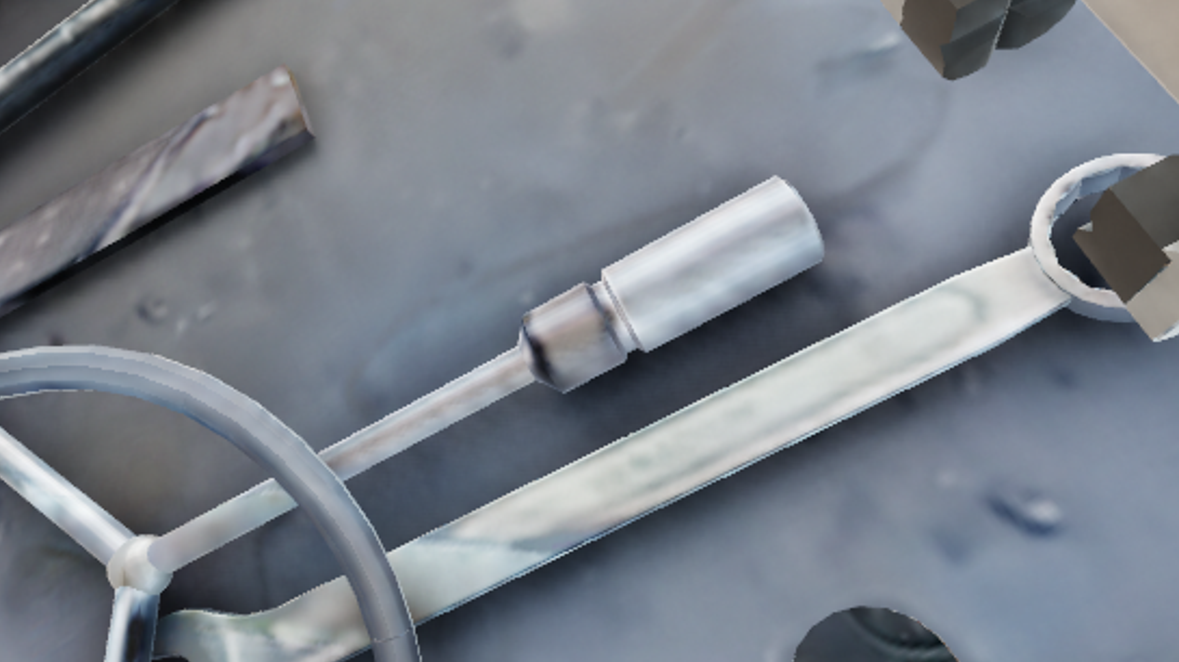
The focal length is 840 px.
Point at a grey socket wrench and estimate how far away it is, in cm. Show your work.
Location: (753, 232)
Edge pixels: (547, 301), (589, 380)
Size in the image = √((589 - 547)² + (380 - 301)²) = 89 px
Physical size ≈ 1.5 cm
Depth = focal length × physical size / size in the image = 840 × 1.5 / 89 = 14.2 cm
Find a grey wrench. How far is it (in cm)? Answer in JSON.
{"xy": [743, 409], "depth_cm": 13.5}
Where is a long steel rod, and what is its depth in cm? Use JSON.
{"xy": [24, 85], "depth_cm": 21.7}
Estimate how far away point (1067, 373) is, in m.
0.128
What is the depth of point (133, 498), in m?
0.179
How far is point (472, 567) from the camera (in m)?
0.143
